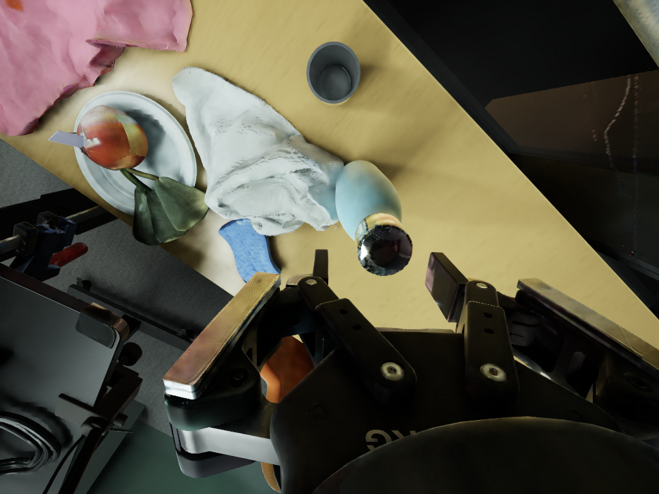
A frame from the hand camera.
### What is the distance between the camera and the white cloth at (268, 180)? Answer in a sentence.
The depth of the white cloth at (268, 180) is 38.6 centimetres.

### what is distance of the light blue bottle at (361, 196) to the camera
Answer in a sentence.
As far as I can tell, the light blue bottle at (361, 196) is 25.1 centimetres from the camera.

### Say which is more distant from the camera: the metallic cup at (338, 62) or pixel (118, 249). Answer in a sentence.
From the camera's viewpoint, the farther of the metallic cup at (338, 62) and pixel (118, 249) is pixel (118, 249).

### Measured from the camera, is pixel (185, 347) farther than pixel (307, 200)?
yes

